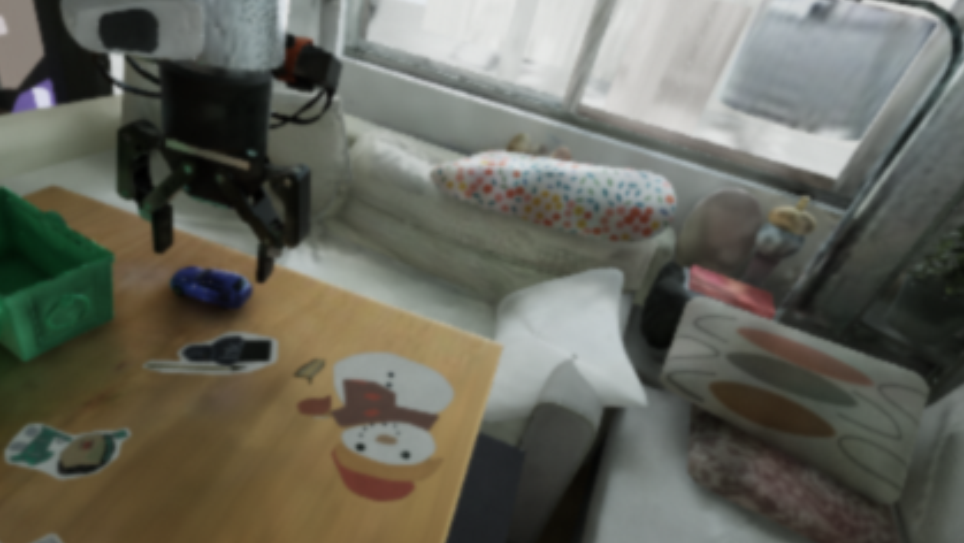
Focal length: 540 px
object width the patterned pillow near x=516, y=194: 0.2 m
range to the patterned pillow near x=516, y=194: 1.6 m
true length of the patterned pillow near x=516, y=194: 0.7 m
